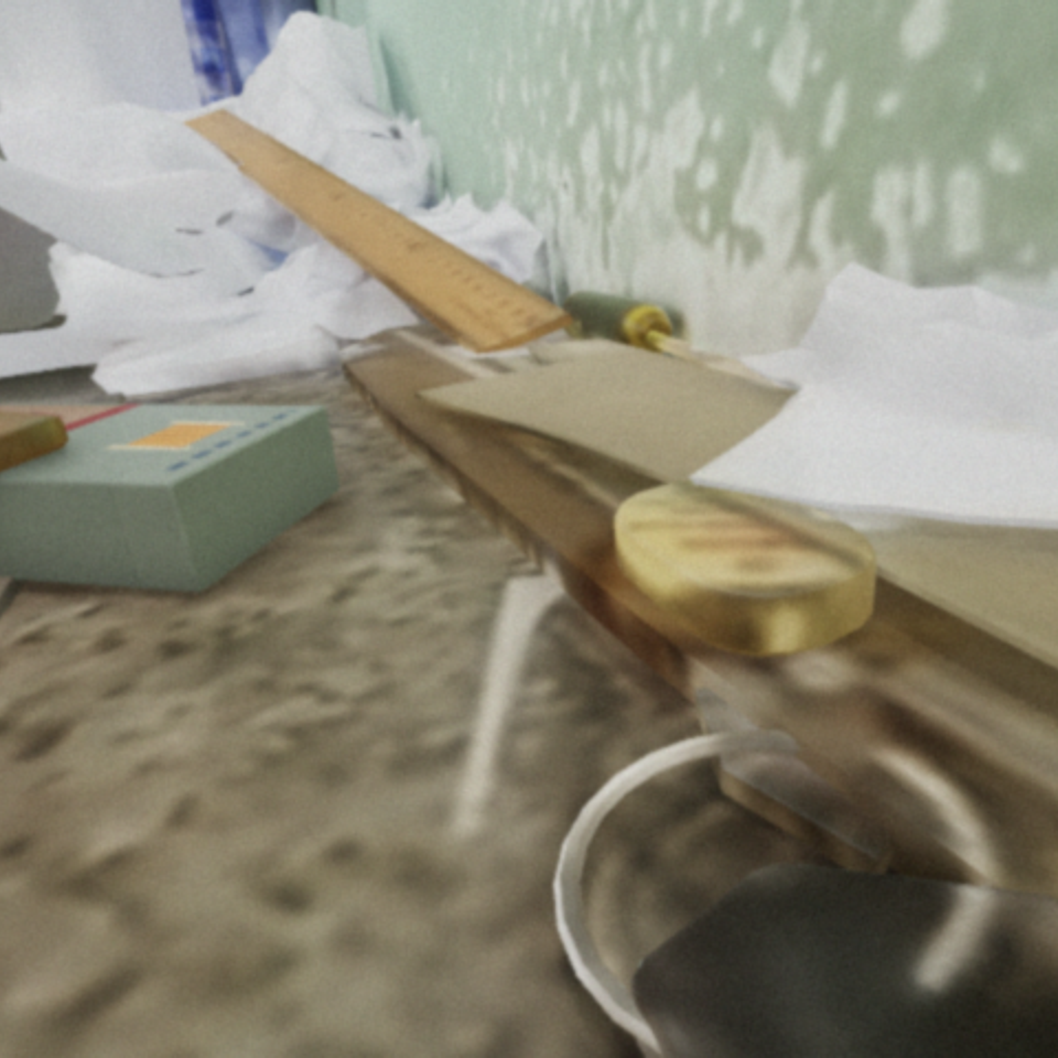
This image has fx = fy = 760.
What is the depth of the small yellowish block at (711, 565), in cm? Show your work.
Physical size ≈ 3.1 cm
Opposite edges: (617, 547), (872, 598)
Apparent size = √((872 − 617)² + (598 − 547)²) = 260 px
Distance = focal length × physical size ÷ apparent size = 760 × 3.1 ÷ 260 = 9.1 cm
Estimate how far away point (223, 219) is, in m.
0.422
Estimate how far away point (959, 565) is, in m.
0.084
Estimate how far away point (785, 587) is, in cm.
8.0
